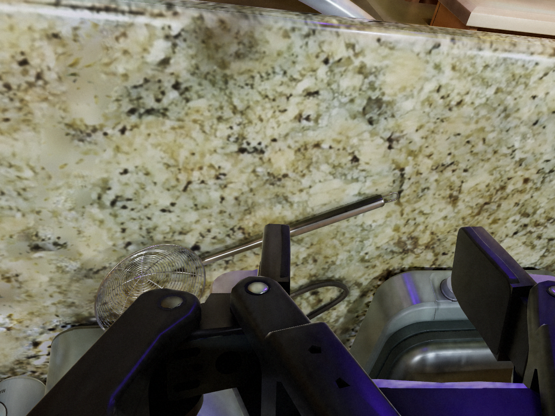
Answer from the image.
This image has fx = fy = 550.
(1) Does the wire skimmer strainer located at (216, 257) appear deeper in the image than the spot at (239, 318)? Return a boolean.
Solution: True
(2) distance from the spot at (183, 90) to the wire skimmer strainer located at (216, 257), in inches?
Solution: 9 in.
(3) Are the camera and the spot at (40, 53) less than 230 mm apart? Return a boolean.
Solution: False
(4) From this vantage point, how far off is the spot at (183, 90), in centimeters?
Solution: 54 cm.
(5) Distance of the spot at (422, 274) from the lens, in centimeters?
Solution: 75 cm.
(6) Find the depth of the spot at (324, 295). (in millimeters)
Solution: 786 mm.
